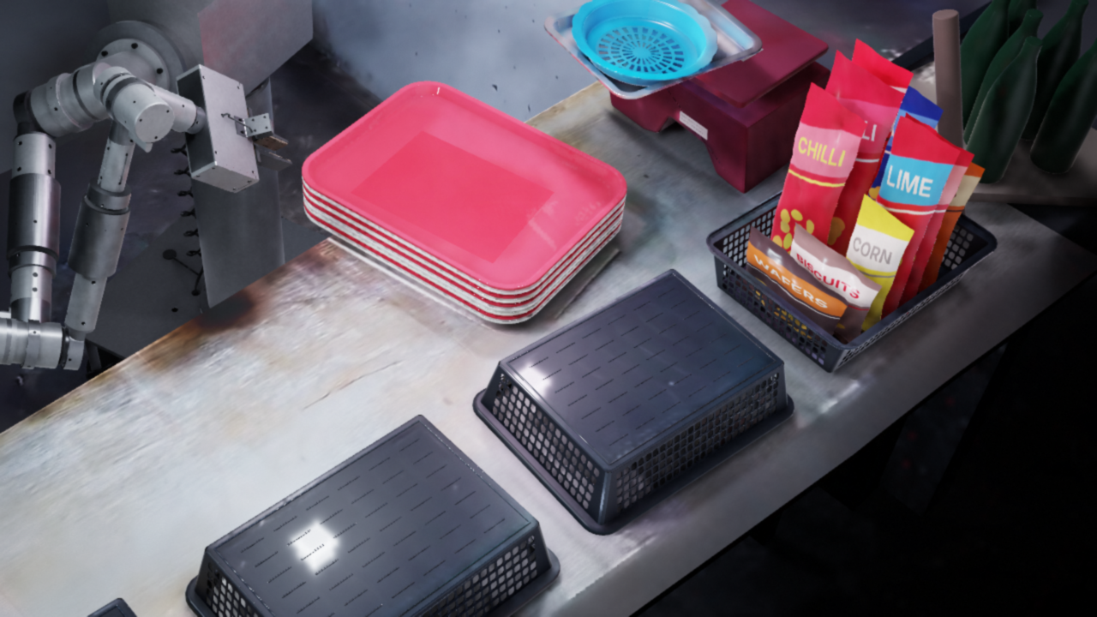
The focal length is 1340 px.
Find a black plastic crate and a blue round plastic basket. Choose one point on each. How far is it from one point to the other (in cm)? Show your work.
Black plastic crate: at (615, 380), depth ≈ 184.4 cm
Blue round plastic basket: at (596, 20), depth ≈ 212.3 cm
Gap across the image ≈ 55.5 cm
Depth gap = 212.3 - 184.4 = 27.9 cm
Straight-line distance = √(gap across the image² + depth gap²) = √(55.5² + 27.9²) = 62.1 cm
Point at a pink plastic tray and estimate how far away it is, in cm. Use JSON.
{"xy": [504, 230], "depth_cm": 206.7}
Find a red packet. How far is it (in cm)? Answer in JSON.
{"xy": [822, 147], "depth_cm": 195.3}
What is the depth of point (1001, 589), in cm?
272.1
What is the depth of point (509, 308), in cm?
198.7
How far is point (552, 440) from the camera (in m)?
1.803
